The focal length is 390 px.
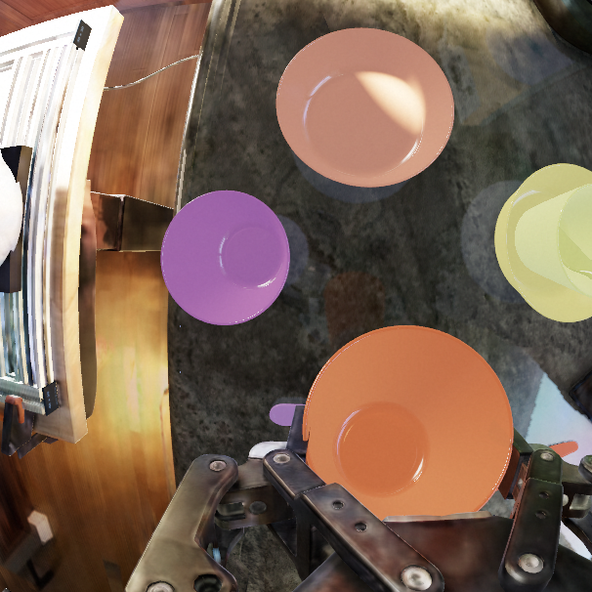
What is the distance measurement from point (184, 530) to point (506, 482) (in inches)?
4.38

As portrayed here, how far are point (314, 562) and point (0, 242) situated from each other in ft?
1.525

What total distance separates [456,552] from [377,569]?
0.024 m

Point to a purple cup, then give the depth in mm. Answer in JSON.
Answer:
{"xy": [218, 264], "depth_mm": 298}

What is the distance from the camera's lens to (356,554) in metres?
0.065

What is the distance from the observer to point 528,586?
0.165ft

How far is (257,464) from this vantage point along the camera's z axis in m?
0.113

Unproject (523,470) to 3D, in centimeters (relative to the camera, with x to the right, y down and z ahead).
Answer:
(7.7, 5.9, 10.6)

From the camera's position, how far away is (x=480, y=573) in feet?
0.200

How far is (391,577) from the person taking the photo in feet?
0.187

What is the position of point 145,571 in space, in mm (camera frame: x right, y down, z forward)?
(-33, 55, 61)

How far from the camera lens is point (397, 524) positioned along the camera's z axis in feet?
0.265

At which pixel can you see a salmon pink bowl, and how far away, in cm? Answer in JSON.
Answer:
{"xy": [369, 111], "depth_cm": 27.6}

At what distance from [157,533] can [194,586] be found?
0.059ft

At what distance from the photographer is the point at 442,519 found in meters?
0.082

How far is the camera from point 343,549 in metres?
0.068
